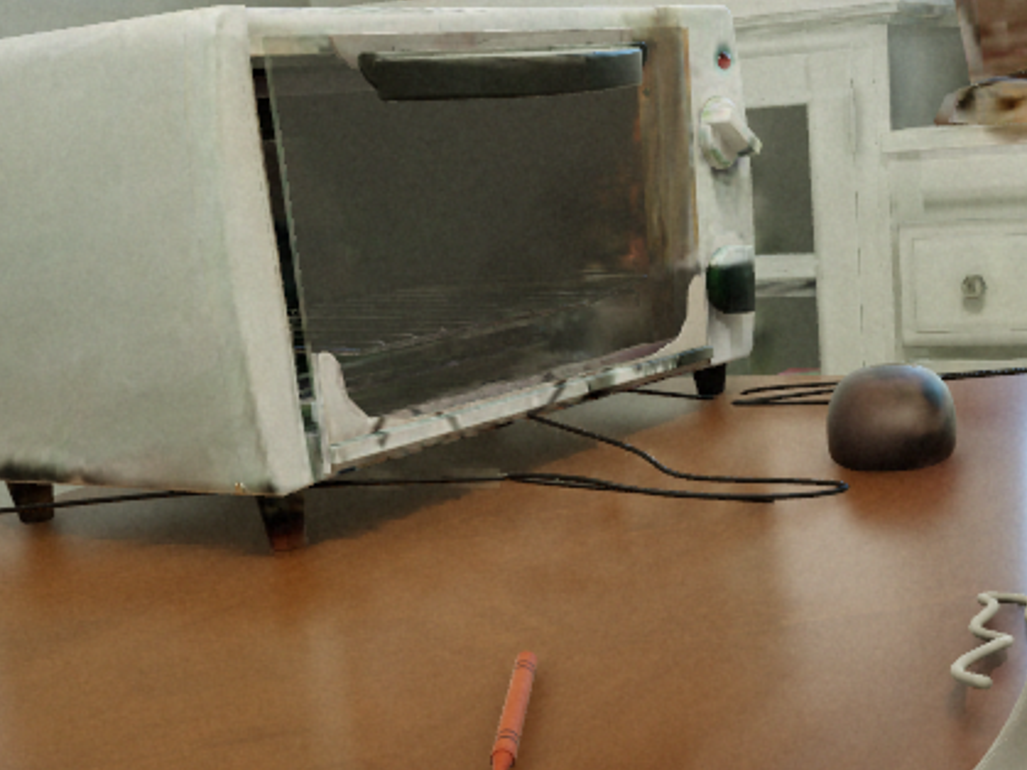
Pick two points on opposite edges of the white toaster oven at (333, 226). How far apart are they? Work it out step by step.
Actual size ≈ 18.0 cm
Opposite edges: (299, 7), (370, 465)
Apparent size = √((370 - 299)² + (465 - 7)²) = 463 px
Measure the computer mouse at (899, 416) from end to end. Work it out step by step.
Actual size ≈ 5.7 cm
Opposite edges: (826, 416), (955, 416)
Apparent size = 955 - 826 = 129 px
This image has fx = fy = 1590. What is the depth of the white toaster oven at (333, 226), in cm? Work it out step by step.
Distance = focal length × actual size / apparent size = 1590 × 18.0 / 463 = 61.8 cm
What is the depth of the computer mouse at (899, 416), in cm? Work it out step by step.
Distance = focal length × actual size / apparent size = 1590 × 5.7 / 129 = 70.3 cm
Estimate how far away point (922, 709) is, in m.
0.43
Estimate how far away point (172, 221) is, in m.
0.60
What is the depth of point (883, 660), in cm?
47.1
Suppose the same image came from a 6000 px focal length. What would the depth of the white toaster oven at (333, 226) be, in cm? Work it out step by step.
Distance = focal length × actual size / apparent size = 6000 × 18.0 / 463 = 233.3 cm
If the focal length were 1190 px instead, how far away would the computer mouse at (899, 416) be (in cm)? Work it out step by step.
Distance = focal length × actual size / apparent size = 1190 × 5.7 / 129 = 52.6 cm
